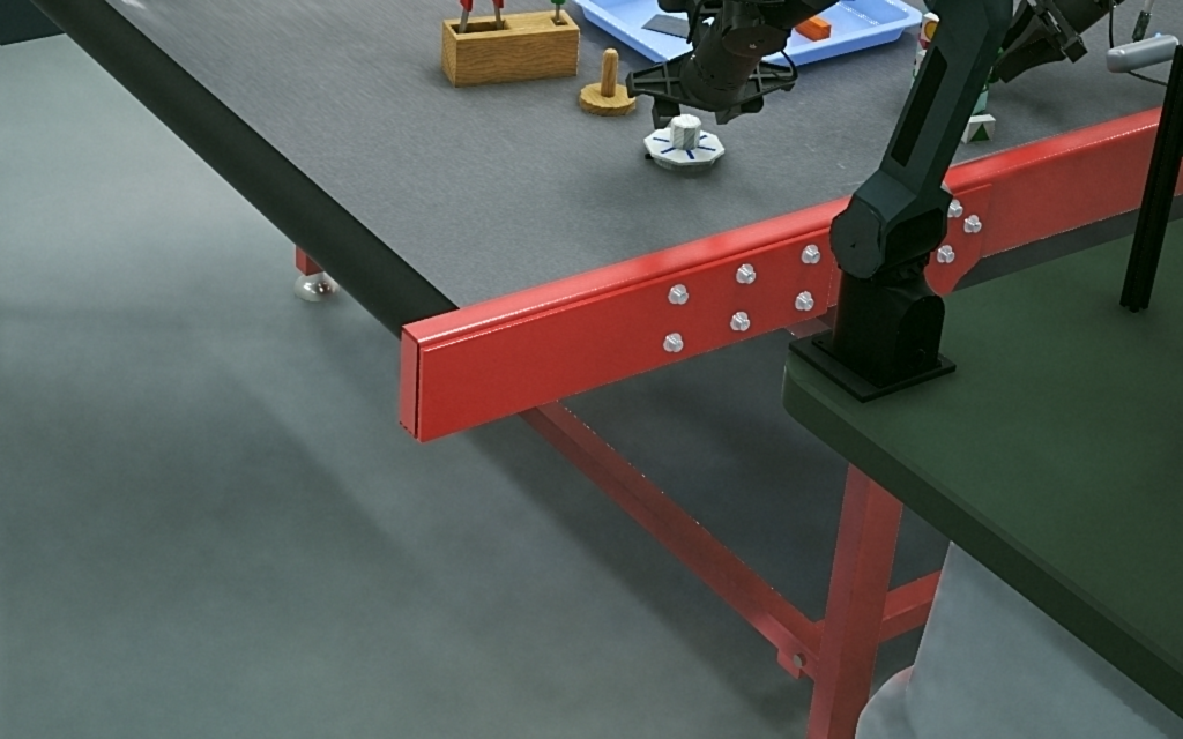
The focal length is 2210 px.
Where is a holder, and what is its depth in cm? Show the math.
Pixel: (470, 57)
Endpoints: (441, 54), (578, 42)
Size in pixels = sqrt((578 - 441)**2 + (54 - 42)**2) = 138 px
Actual size ~ 14.8 cm
Distance = focal length * actual size / size in pixels = 2210 * 14.8 / 138 = 237.0 cm
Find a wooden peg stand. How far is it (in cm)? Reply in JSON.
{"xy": [601, 99], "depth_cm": 232.7}
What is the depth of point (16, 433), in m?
3.16
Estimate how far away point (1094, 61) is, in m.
2.52
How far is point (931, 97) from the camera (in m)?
1.84
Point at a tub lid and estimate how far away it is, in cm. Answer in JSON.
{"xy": [678, 147], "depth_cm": 223.1}
